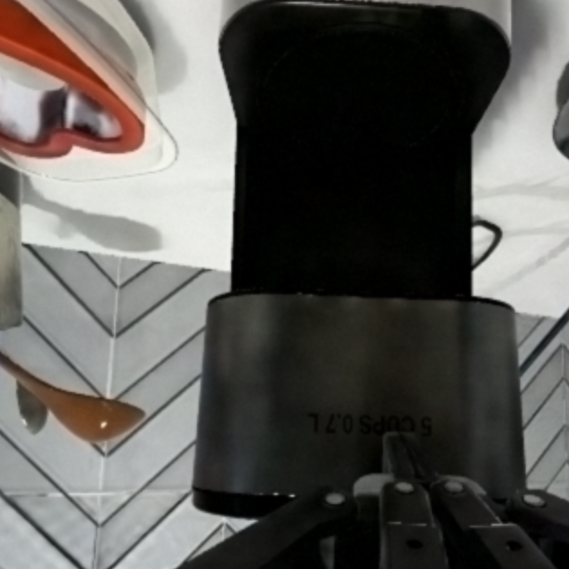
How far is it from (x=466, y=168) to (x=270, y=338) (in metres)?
0.18

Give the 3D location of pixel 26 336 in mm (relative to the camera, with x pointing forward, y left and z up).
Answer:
(619, 302, -72)

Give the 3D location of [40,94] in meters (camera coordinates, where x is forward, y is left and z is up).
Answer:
(0.337, 0.141, 0.106)

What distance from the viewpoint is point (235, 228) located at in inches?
11.71

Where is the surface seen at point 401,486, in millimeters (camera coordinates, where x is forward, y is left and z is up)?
(113, -30, -51)

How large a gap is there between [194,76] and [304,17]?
13.0 centimetres

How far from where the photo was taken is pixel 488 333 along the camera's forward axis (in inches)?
7.29

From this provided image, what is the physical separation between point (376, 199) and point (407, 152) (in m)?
0.03

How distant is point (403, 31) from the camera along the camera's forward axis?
0.24m

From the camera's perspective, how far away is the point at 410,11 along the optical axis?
9.11 inches

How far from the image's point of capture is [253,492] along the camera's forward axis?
167mm

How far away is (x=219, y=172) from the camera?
1.509 ft

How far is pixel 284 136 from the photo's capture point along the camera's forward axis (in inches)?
12.65

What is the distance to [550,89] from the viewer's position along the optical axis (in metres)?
0.33

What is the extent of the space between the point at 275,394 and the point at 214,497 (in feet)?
0.15

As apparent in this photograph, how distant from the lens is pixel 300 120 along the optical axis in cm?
30.5
